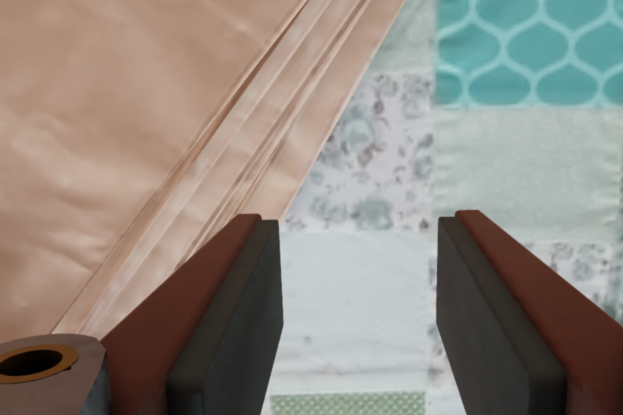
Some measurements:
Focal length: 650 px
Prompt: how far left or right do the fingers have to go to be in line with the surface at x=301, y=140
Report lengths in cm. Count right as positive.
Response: -2.3

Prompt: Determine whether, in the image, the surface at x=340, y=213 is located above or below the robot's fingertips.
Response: above

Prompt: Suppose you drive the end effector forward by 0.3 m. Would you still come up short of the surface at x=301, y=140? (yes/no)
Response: no

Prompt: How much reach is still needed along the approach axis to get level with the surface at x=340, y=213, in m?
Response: 0.192

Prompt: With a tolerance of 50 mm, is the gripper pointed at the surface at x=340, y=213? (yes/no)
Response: yes

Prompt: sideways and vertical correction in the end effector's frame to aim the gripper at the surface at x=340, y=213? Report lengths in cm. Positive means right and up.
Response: (-0.6, -3.2)

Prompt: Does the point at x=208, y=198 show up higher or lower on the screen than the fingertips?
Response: higher

